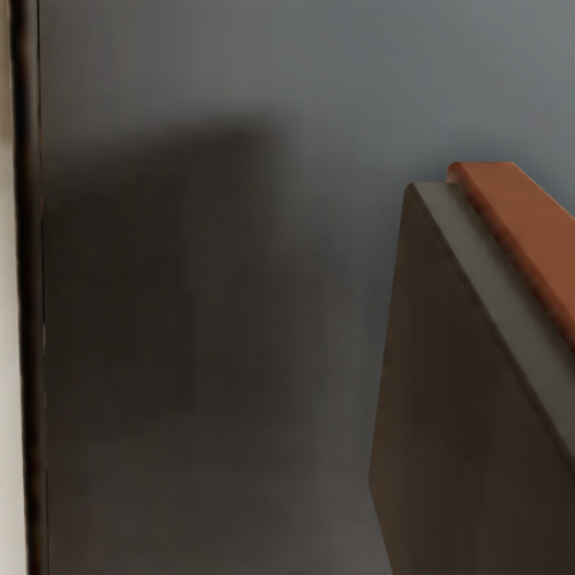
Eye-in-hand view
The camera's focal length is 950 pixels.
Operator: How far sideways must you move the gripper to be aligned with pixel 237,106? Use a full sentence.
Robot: Laterally, pixel 237,106 lies away from the gripper tips by 0.006 metres right.
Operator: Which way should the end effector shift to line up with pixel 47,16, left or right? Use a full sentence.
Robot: Pixel 47,16 lies to the gripper's left.
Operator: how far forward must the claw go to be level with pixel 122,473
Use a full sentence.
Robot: The remaining forward travel before the fingers are even with pixel 122,473 is 0.027 metres.
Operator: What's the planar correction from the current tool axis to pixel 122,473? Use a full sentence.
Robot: The alignment correction needed for pixel 122,473 in the end effector's frame is 0.005 metres left and 0.034 metres down.
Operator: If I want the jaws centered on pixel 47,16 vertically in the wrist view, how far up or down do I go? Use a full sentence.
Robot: According to the wrist camera, pixel 47,16 sits relative to the claw's center line at 0.016 metres up.
